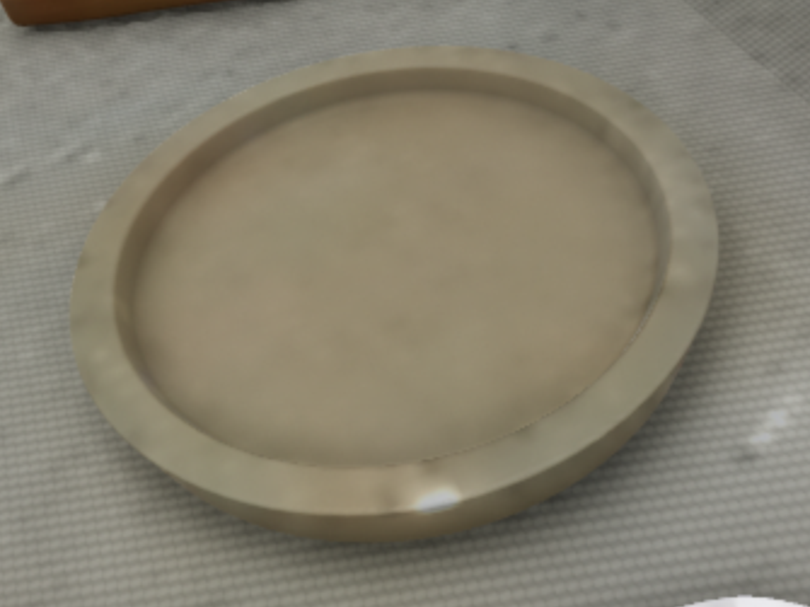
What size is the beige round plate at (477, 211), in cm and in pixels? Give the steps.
Actual size ~ 12.3 cm
Opposite edges: (70, 293), (713, 293)
Apparent size = 713 - 70 = 643 px
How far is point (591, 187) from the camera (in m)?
0.176
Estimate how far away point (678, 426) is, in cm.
15.1
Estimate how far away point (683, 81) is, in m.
0.211
